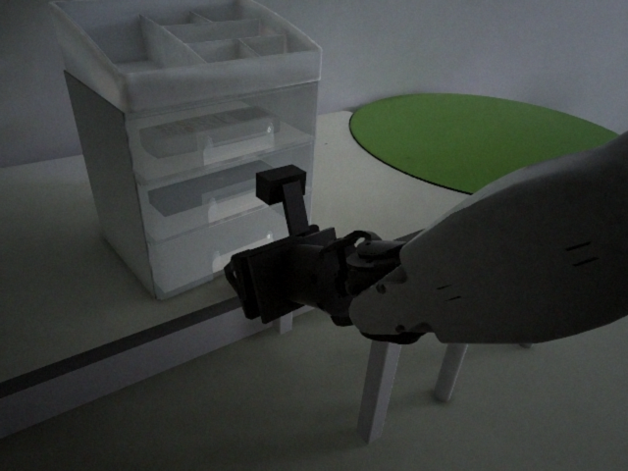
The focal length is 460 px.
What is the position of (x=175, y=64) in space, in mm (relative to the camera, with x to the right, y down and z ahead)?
(-142, -175, 469)

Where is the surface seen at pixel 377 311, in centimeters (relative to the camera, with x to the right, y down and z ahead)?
(4.3, 5.2, 31.2)

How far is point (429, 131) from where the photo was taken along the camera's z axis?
962mm

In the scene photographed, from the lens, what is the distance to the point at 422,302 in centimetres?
29.2

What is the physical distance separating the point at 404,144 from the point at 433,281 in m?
0.65

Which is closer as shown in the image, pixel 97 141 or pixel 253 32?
pixel 97 141

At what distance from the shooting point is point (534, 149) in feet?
2.99

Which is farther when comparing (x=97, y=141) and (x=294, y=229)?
(x=97, y=141)

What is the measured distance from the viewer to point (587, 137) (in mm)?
985

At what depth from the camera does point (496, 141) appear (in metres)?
0.94

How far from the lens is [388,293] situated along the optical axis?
0.30 meters

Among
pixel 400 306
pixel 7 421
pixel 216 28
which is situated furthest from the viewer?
pixel 7 421

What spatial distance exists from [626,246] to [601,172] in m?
0.04

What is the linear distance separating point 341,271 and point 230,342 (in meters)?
0.85

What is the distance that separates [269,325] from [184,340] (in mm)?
238

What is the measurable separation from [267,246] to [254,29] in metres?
0.27

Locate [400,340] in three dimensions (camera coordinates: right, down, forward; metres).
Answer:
(0.063, 0.076, 0.331)

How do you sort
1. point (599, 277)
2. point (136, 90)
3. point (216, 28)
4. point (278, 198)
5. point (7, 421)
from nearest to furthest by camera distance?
1. point (599, 277)
2. point (136, 90)
3. point (278, 198)
4. point (216, 28)
5. point (7, 421)

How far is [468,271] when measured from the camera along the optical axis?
270 mm

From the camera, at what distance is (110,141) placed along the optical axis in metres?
0.43

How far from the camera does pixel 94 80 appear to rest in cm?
41.0

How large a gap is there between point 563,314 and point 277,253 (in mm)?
250

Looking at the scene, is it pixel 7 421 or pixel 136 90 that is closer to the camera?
pixel 136 90
